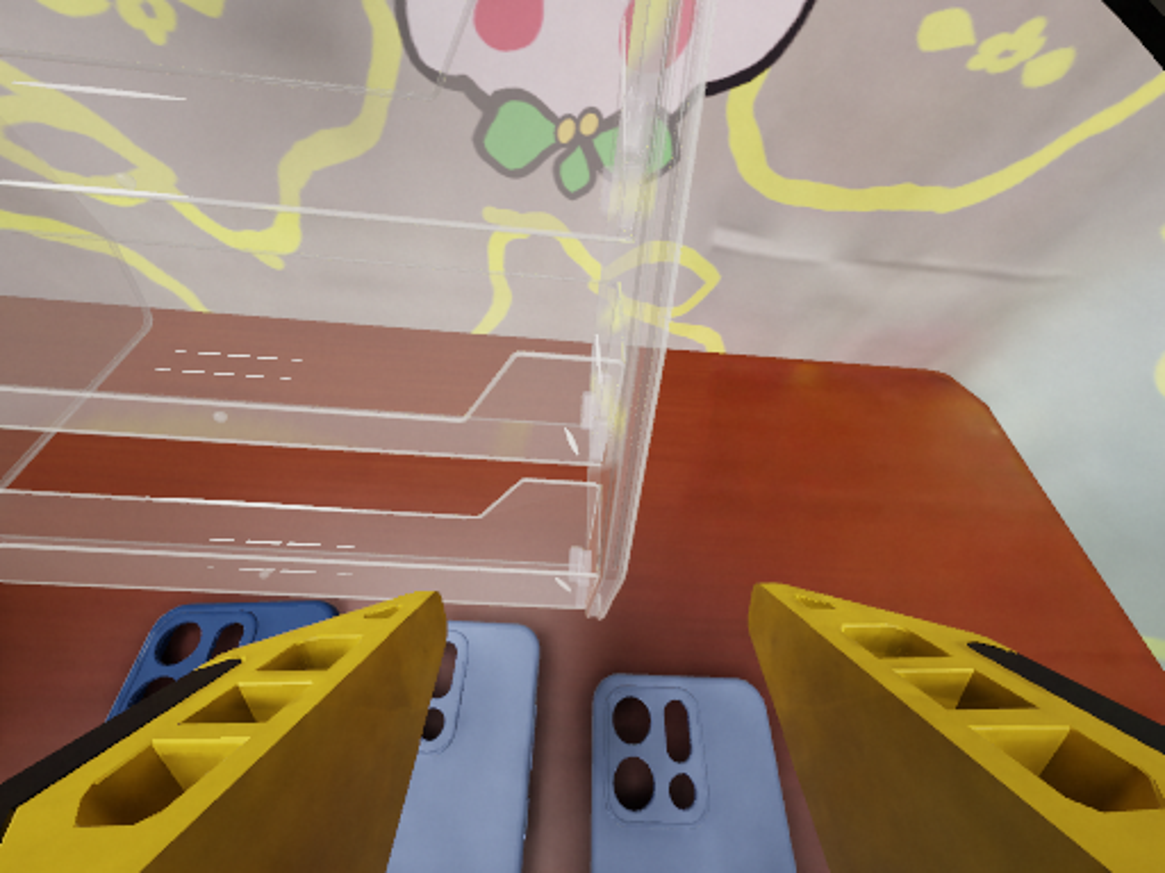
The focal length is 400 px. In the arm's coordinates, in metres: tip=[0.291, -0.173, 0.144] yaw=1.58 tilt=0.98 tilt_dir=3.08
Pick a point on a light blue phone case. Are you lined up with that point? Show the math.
Light blue phone case: at (722, 810)
Where the gripper would land, going straight down: (571, 651)
Error right in the picture ≈ 0.057 m
Error up in the picture ≈ -0.054 m
Picture right, in the arm's axes = (cos(yaw), sin(yaw)) = (cos(1.58), sin(1.58)) = (-0.009, 1.000)
Picture up, in the arm's axes = (-sin(yaw), cos(yaw)) = (-1.000, -0.009)
Move = error right × picture right + error up × picture up = 0.057 × (-0.009, 1.000) + (-0.054) × (-1.000, -0.009) = (0.053, 0.057) m
Goal = tip + move = (0.291, -0.173) + (0.053, 0.057) = (0.344, -0.116) m
Length of the move = √(0.053² + 0.057²) = 0.078 m
Lined up (within 0.02 m)? 0.078 ≥ 0.02, so no
